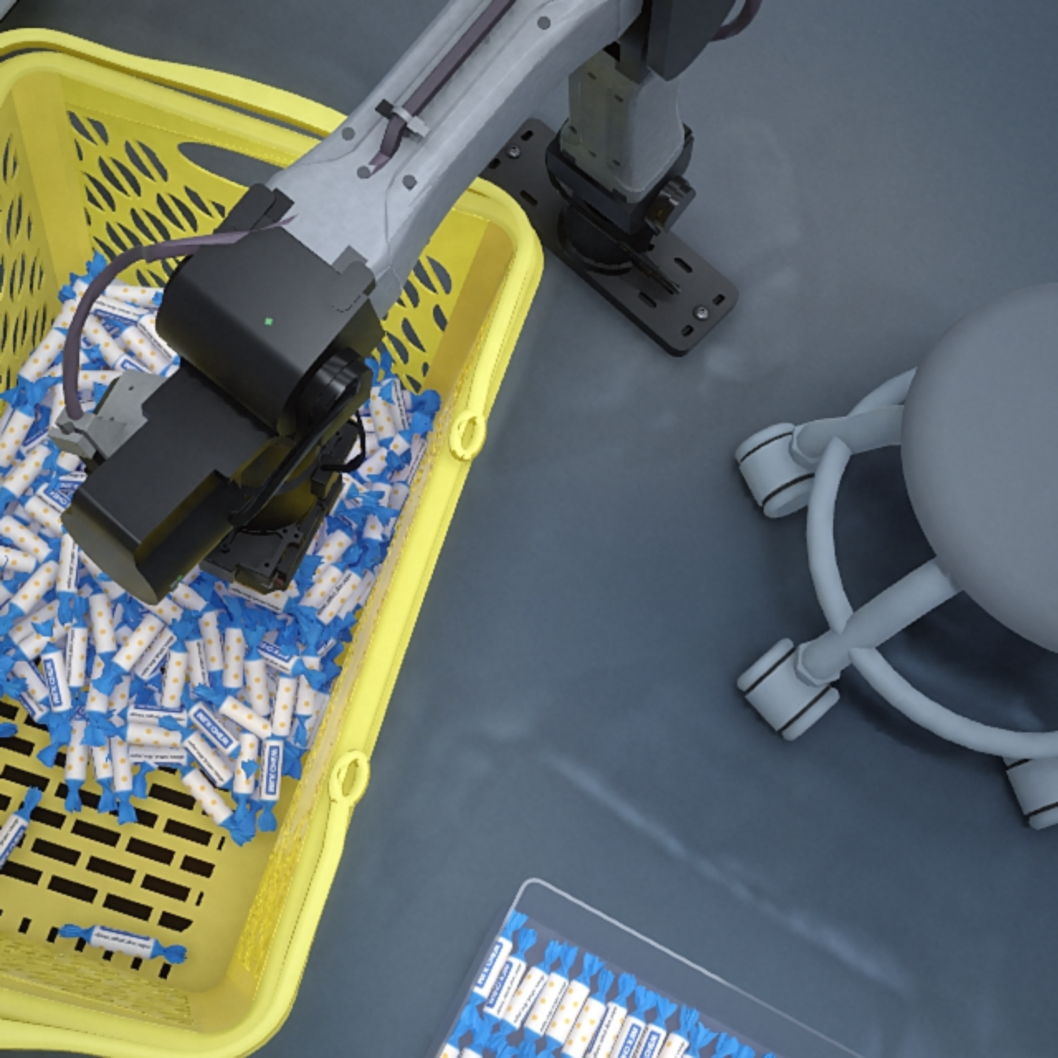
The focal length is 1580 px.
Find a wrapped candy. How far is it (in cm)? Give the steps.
Position in the image: (126, 946)
Opposite edges: (61, 927), (183, 956)
Size in pixels = √((183 - 61)² + (956 - 927)²) = 125 px
Physical size ≈ 7.0 cm
Depth = focal length · physical size / size in pixels = 1580 · 7.0 / 125 = 88.5 cm
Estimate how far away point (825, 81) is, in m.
1.19
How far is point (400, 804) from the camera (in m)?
0.95
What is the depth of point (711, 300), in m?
1.09
